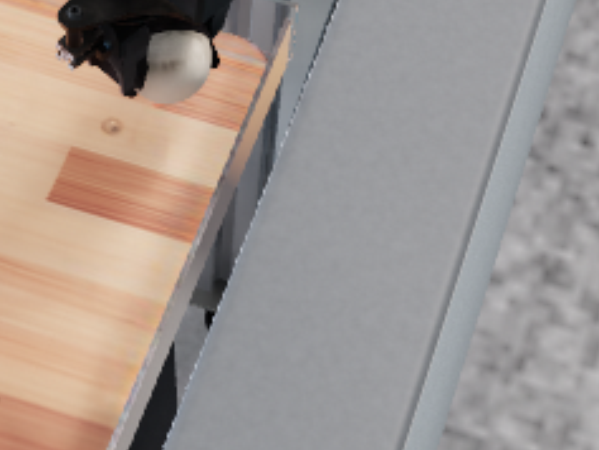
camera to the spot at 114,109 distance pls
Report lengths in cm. 92.5
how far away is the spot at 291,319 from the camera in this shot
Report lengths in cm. 53.5
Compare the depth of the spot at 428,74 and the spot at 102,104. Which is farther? spot at 102,104
